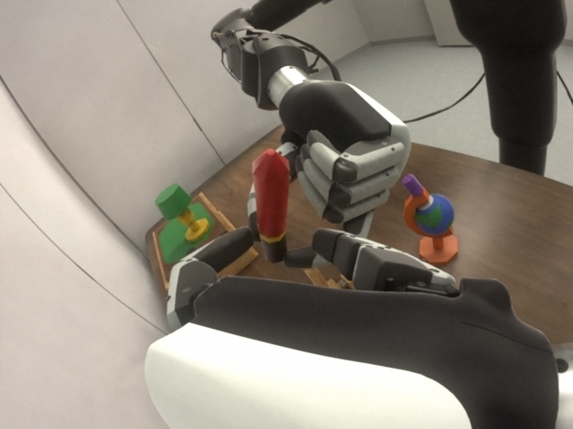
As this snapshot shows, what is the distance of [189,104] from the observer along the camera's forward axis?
2.535 feet

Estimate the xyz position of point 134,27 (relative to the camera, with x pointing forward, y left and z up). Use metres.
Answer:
(0.602, 0.428, 0.527)

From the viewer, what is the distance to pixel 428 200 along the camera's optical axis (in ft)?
0.928

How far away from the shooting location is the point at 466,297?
2.42 inches

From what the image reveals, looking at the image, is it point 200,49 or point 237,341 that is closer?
point 237,341

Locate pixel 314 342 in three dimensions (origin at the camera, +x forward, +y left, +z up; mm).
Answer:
(59, -6, -29)

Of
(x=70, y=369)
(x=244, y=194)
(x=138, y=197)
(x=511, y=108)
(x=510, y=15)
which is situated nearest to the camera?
(x=70, y=369)

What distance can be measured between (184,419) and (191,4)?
37.20 inches

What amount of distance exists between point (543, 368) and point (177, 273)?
0.435ft

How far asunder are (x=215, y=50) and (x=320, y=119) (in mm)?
730

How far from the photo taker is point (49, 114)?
0.555 metres

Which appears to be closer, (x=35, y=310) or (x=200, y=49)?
(x=35, y=310)

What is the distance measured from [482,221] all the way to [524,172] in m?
0.135

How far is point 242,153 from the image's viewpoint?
0.909m

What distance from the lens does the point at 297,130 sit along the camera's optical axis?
0.246 meters

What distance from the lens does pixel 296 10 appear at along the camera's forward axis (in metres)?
0.419

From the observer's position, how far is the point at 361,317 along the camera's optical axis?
0.206 ft
